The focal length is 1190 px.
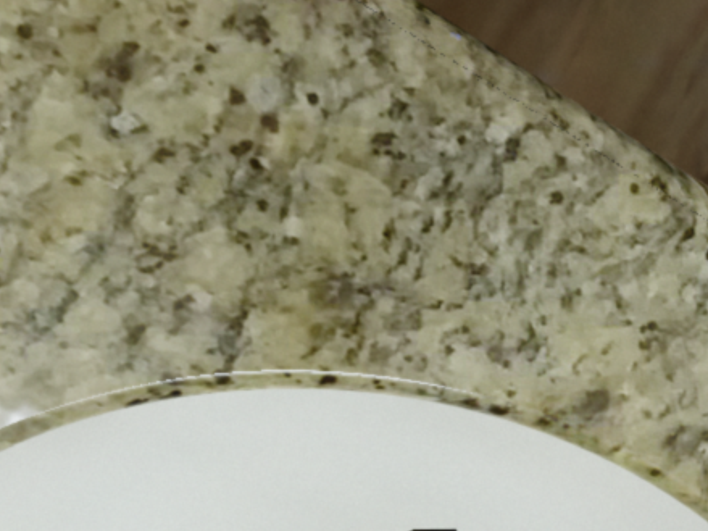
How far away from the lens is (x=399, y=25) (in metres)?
0.37

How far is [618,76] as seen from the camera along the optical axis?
1218 mm

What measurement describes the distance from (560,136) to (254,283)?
0.11 metres

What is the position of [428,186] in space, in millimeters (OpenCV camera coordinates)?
(24, -25, 378)

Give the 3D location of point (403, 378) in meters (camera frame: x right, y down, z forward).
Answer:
(0.016, 0.036, 0.382)

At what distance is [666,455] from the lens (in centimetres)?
39.0

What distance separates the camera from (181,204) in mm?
373

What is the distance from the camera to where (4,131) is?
14.50 inches

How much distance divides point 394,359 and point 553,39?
0.89 metres

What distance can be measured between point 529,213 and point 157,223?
115mm

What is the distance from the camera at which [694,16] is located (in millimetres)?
1219

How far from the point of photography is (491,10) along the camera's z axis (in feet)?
3.95

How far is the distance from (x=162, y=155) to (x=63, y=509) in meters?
0.18

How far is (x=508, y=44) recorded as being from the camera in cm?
120.8

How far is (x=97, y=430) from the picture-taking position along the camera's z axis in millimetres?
459

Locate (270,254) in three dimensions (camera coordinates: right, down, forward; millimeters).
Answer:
(-25, -3, 376)
